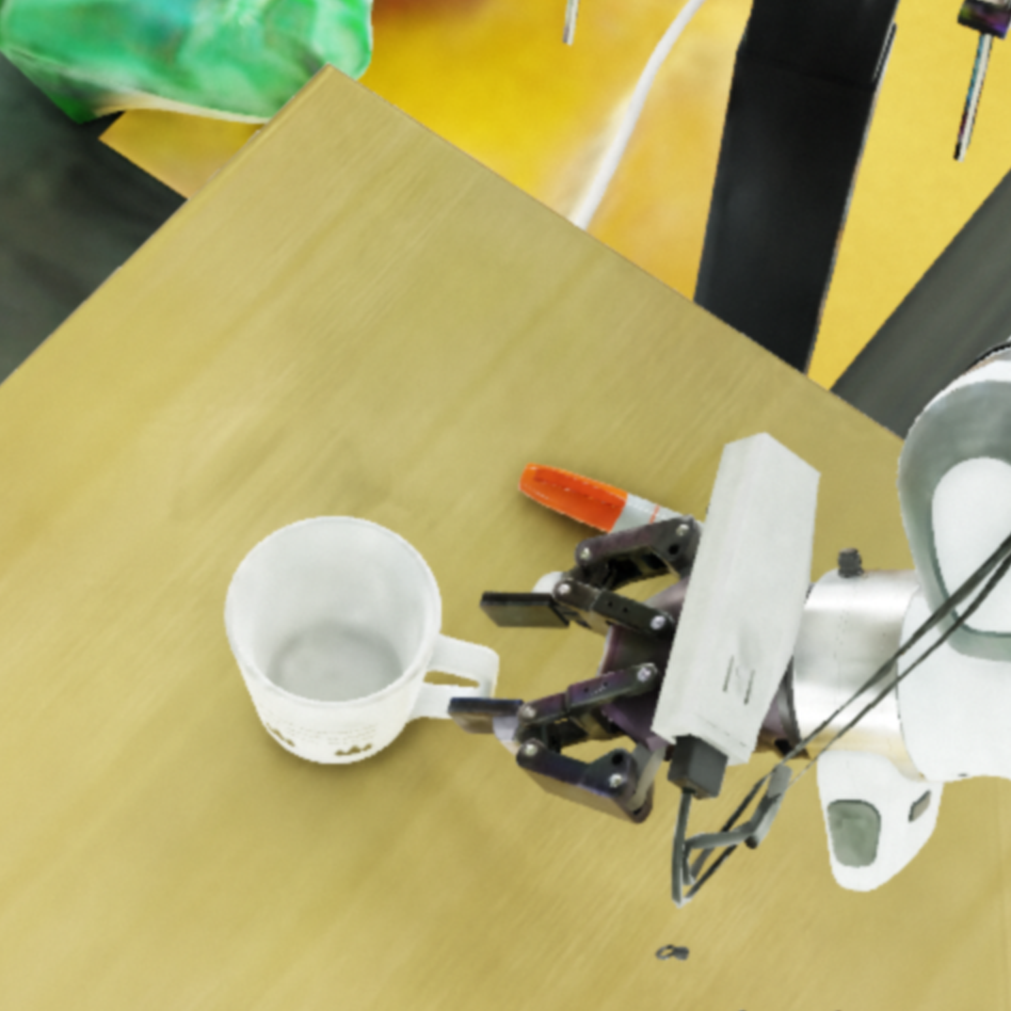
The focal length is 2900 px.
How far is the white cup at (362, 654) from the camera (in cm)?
133.7
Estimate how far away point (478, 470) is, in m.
1.42
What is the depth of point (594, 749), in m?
1.35
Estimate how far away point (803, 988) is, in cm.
130.1
